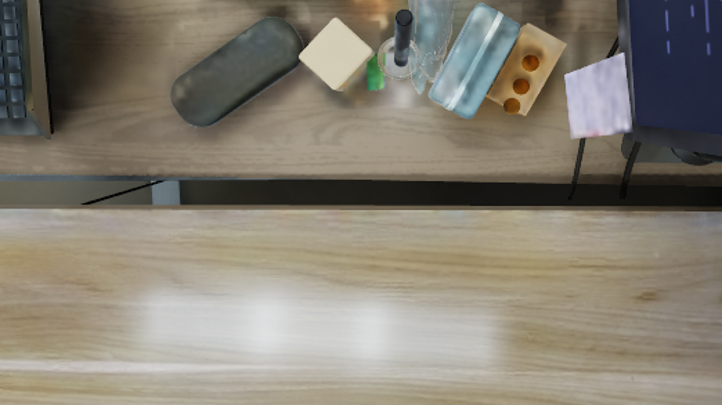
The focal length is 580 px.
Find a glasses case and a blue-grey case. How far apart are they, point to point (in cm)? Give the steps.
Glasses case: at (249, 78), depth ≈ 61.4 cm
Blue-grey case: at (468, 72), depth ≈ 56.2 cm
Offset in the image plane ≈ 22.3 cm
Depth offset = 61.4 - 56.2 = 5.2 cm
Total distance = √(offset in the image plane² + depth offset²) = √(22.3² + 5.2²) = 22.9 cm
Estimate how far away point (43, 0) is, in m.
0.654
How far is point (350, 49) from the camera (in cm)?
58.6
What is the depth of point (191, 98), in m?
0.619
